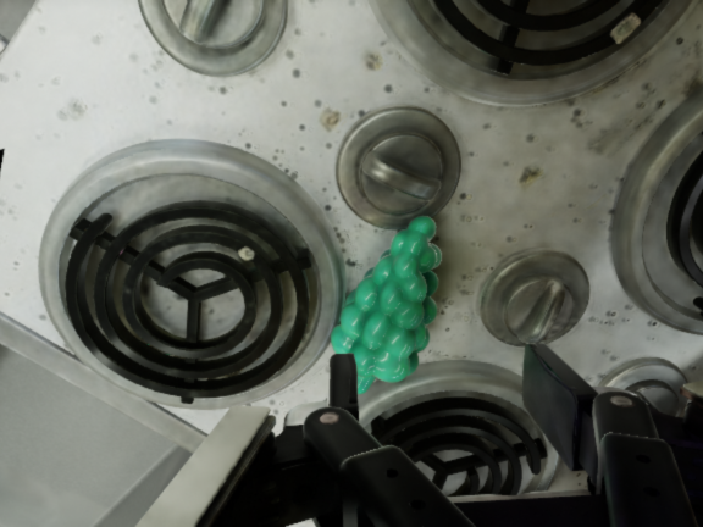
Input: Let me know the depth of the green bumpy toy near <402, 281>.
A) 21.6 cm B) 195.6 cm C) 93.9 cm D) 45.1 cm
Output: A
Input: Where along the depth axis is the hob knob near <540, 310>, counting from the camera?
A) 40.2 cm B) 23.9 cm
Output: B
Input: If I'm looking through this camera, how far away is the spot at pixel <447, 293>?
A) 25.2 cm B) 48.8 cm C) 6.8 cm D) 13.1 cm
Output: A
Input: From where the camera sits, does the spot at pixel <504, 489> lie nearer than the spot at pixel <0, 183>?
A) Yes B) No
Output: B
Input: What is the distance between the camera and the spot at pixel <169, 349>?
A) 23.6 cm B) 47.3 cm C) 94.8 cm D) 11.8 cm
Output: A
Input: which is deeper the spot at pixel <498, 109> or the spot at pixel <215, 393>
A) the spot at pixel <215, 393> B) the spot at pixel <498, 109>
Output: A
